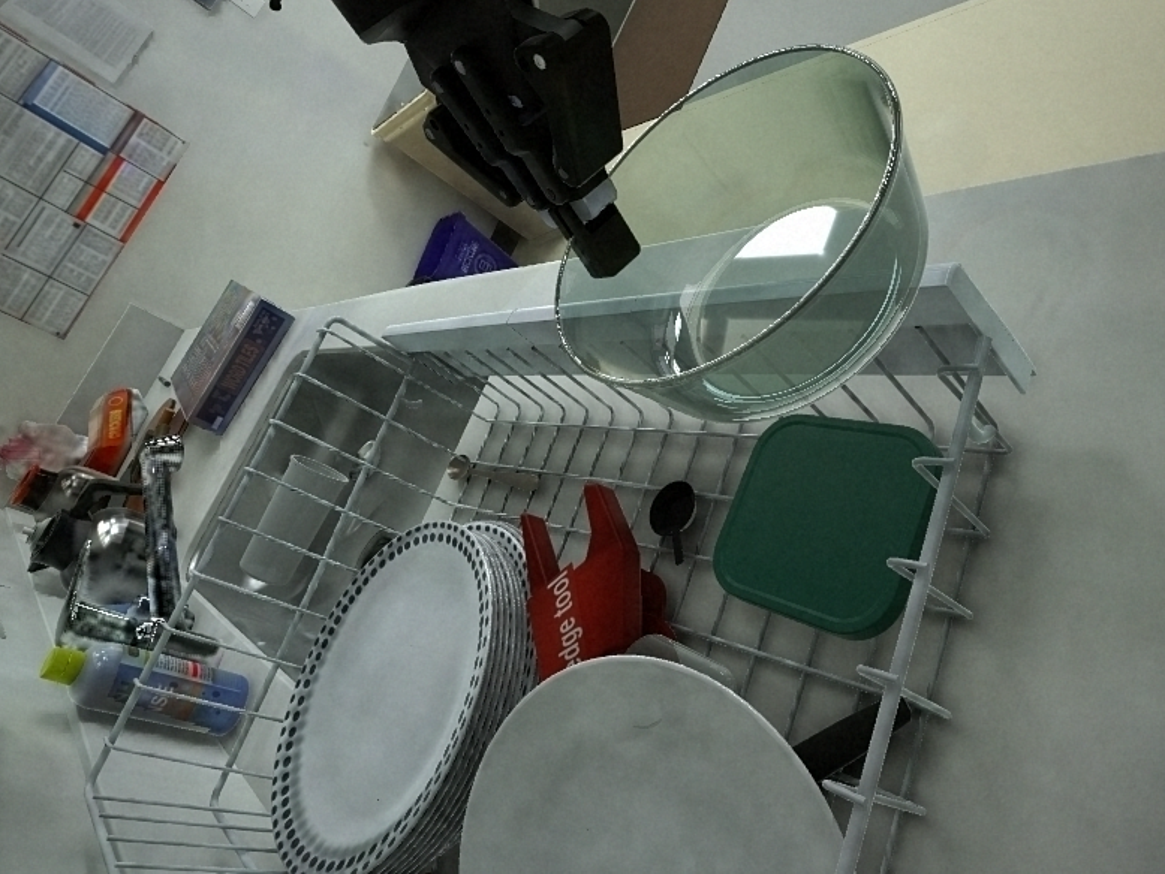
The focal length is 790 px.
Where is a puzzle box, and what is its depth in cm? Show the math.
Pixel: (235, 376)
Edge pixels: (207, 430), (275, 305)
Span in pixels = sqrt((275 - 207)^2 + (430 - 305)^2) = 142 px
True span: about 26.7 cm
Distance from the camera = focal length * true span / span in pixels = 790 * 26.7 / 142 = 148.5 cm
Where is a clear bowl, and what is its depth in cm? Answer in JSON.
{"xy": [782, 187], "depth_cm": 35.3}
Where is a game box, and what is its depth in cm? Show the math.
Pixel: (195, 368)
Edge pixels: (178, 399), (246, 287)
Span in pixels = sqrt((246 - 178)^2 + (399 - 287)^2) = 131 px
True span: about 26.5 cm
Distance from the camera = focal length * true span / span in pixels = 790 * 26.5 / 131 = 159.8 cm
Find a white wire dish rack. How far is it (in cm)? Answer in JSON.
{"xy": [945, 300], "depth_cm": 33.7}
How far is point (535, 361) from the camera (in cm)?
68.1
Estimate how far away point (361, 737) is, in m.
0.598
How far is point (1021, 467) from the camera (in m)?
0.407
